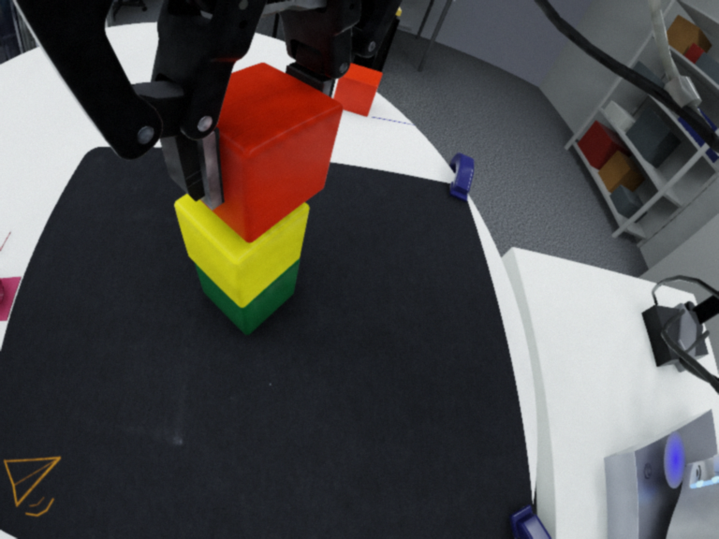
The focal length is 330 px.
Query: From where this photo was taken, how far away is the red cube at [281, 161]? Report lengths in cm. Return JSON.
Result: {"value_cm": 10.8}
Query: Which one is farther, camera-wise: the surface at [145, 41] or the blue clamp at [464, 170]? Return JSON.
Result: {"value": "surface at [145, 41]"}
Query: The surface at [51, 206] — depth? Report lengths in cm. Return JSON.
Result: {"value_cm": 21.9}
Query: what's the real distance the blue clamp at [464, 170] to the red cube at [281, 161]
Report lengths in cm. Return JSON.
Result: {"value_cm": 29.0}
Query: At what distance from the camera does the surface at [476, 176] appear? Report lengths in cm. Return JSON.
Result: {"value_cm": 174.1}
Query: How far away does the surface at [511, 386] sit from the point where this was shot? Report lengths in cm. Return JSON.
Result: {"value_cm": 24.8}
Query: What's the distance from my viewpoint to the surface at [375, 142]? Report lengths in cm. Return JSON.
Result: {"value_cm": 37.2}
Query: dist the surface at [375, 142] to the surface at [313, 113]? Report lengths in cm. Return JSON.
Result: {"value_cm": 28.2}
